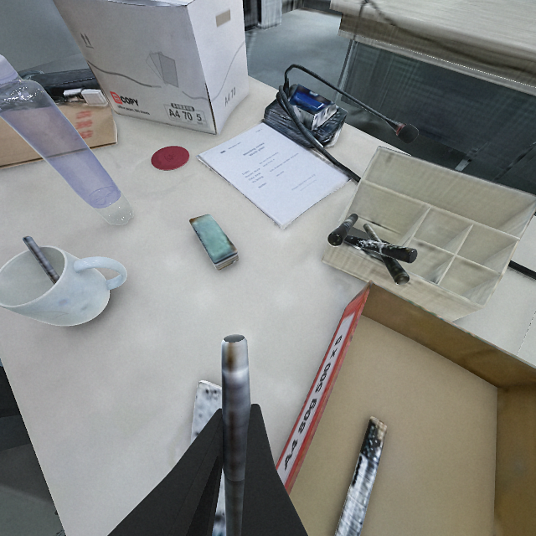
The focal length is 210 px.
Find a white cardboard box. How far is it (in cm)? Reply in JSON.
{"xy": [192, 42], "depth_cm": 40.5}
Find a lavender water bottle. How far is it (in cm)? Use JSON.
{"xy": [61, 141], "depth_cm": 27.7}
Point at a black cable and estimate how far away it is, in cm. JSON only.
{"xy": [291, 113], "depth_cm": 53.0}
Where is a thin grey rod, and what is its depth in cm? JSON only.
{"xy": [54, 280], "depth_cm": 28.6}
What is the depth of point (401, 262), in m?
0.351
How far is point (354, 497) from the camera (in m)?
0.221
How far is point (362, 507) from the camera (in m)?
0.216
